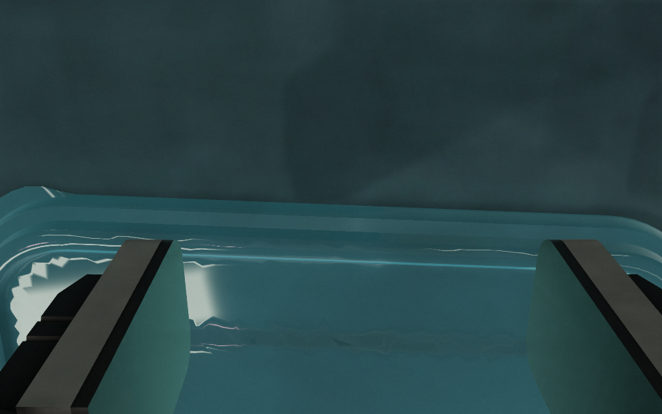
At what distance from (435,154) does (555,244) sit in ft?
0.124

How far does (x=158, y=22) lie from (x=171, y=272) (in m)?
0.047

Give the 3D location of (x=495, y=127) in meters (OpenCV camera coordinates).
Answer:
(0.030, -0.014, 0.121)

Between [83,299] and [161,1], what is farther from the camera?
[161,1]

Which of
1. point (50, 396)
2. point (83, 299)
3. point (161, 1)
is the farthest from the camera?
point (161, 1)

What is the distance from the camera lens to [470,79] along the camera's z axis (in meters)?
0.117

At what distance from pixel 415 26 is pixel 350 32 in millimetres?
11

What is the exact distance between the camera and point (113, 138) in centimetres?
12.2

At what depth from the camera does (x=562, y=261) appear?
8.6 centimetres

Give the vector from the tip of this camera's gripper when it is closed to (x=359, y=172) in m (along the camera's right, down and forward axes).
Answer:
(0.001, -0.021, 0.029)

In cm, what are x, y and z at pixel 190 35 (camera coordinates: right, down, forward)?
(-2.4, -2.9, 11.4)

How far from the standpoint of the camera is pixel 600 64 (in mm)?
116

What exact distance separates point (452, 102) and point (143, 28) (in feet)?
0.183

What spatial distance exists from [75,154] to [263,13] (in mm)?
44

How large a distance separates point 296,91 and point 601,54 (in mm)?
54

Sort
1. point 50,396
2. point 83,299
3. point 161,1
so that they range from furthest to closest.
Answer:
point 161,1 > point 83,299 > point 50,396

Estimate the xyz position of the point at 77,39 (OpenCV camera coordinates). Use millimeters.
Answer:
(-44, -29, 114)

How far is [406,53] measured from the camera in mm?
115

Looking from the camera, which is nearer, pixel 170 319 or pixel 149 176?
pixel 170 319

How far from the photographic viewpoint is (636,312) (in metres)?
0.074

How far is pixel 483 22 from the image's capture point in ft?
0.371

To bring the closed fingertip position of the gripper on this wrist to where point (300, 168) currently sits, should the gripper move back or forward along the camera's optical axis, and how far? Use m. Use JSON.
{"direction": "forward", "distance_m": 0.029}

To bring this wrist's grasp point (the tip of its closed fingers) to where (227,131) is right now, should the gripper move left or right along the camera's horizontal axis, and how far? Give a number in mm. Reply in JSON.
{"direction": "left", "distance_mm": 23}

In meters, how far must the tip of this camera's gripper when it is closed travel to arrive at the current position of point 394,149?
0.038

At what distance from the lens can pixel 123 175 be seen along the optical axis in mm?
124

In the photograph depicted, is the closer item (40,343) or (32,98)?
(40,343)

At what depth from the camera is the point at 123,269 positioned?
8.3 cm
